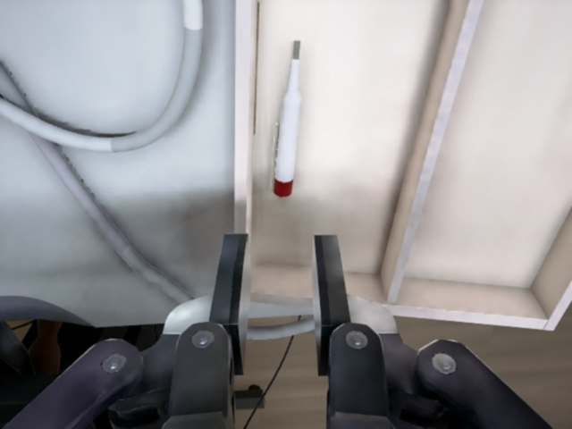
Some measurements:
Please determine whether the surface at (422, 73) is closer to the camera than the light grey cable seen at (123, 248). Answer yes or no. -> Yes
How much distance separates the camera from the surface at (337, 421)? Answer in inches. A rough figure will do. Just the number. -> 3
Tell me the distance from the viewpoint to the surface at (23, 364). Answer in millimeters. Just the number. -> 418
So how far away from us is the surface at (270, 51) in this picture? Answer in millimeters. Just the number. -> 204
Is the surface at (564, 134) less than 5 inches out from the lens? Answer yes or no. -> No
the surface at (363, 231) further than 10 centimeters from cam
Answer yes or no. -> Yes
